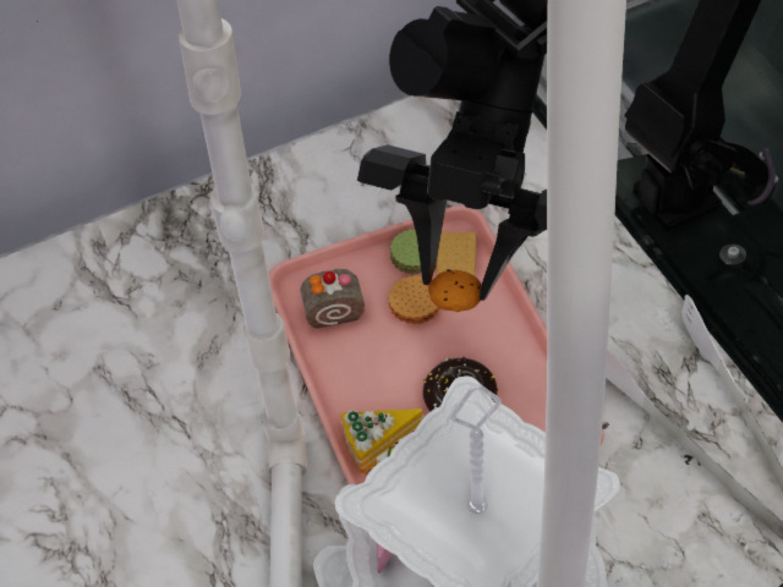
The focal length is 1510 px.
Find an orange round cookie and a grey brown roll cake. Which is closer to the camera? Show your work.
Orange round cookie: at (452, 283), depth ≈ 122.9 cm
Grey brown roll cake: at (318, 301), depth ≈ 139.4 cm
Comparison: 122.9 < 139.4
Closer to the camera: orange round cookie
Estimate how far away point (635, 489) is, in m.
1.302
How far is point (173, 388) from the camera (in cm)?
139.3
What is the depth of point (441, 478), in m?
1.020
